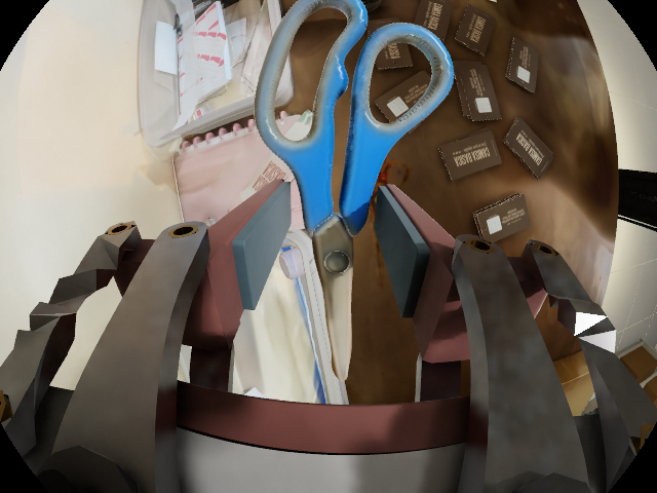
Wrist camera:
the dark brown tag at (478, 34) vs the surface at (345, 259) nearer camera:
surface at (345, 259)
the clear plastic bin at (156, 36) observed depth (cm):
24.6
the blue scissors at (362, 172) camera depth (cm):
9.3
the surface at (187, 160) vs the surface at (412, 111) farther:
surface at (187, 160)
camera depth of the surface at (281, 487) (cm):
1.3
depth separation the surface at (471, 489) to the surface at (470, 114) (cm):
28.1
